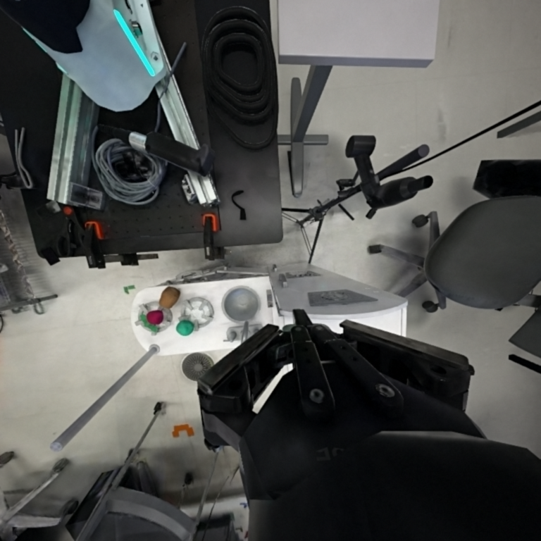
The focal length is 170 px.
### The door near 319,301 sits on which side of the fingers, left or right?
right

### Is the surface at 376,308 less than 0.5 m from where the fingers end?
yes

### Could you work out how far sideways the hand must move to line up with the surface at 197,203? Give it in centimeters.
19.3 left

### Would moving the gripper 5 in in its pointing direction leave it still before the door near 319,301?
yes

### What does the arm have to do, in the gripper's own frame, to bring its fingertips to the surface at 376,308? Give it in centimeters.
16.4 right / 4.1 down / 12.5 forward

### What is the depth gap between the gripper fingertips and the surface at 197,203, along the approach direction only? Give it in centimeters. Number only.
27.2

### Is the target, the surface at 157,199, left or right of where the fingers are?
left

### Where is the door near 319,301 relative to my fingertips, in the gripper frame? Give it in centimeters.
7.8 right / 4.5 down / 17.4 forward

